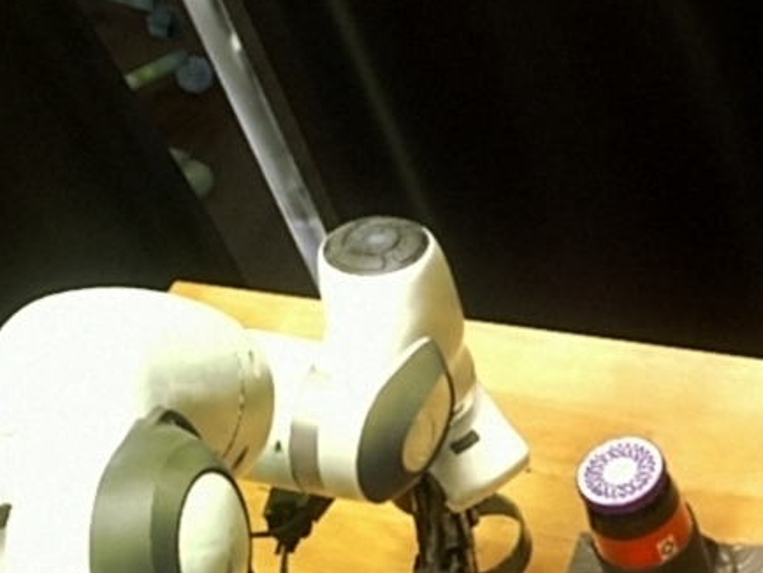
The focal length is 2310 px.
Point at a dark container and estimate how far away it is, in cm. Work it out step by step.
Position in the image: (642, 526)
Edge pixels: (595, 543), (687, 508)
Apparent size = sqrt((687 - 595)**2 + (543 - 508)**2) = 98 px
Actual size ~ 7.1 cm
Depth = focal length * actual size / apparent size = 2310 * 7.1 / 98 = 167.4 cm
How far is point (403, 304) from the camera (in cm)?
144.4
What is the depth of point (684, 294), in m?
2.27
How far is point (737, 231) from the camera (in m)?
2.16
